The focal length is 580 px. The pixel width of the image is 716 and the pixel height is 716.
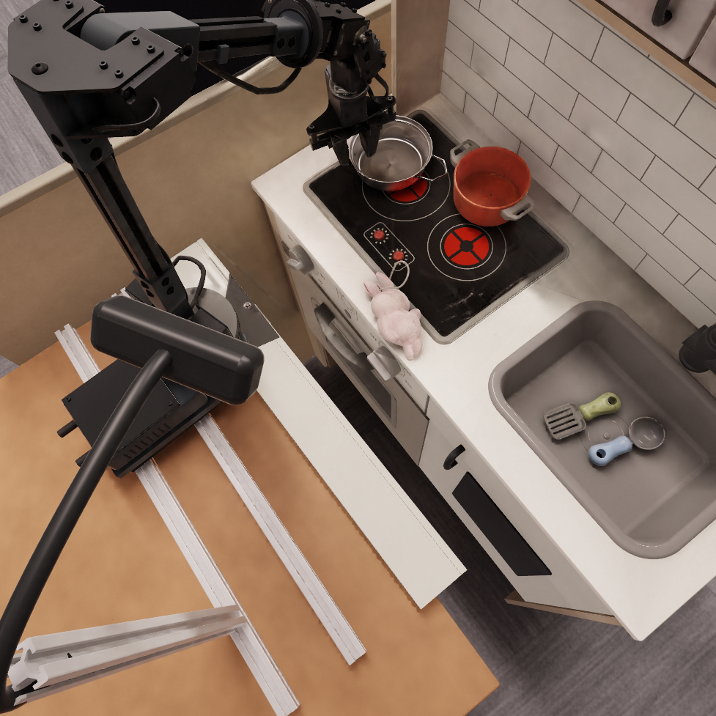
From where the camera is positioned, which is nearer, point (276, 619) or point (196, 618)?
point (196, 618)

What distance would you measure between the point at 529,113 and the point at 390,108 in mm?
153

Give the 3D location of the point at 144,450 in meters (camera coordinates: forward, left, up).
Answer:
(0.608, 0.225, -0.097)

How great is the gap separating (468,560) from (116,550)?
74.3cm

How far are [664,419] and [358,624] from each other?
40.1 cm

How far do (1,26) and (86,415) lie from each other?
1.82 meters

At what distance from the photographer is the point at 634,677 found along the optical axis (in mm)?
1076

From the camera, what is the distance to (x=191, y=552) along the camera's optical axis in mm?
607

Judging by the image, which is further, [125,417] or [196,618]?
[196,618]

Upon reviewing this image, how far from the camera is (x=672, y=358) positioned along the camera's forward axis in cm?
61.4

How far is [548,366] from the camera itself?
0.68 m

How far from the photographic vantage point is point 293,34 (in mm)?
452

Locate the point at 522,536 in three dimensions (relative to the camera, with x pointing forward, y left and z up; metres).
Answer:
(0.684, -0.190, -0.208)

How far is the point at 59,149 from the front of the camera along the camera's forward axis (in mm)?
354

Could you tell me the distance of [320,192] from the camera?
71.3 centimetres

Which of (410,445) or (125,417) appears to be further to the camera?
(410,445)

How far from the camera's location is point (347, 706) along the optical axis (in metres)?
0.56
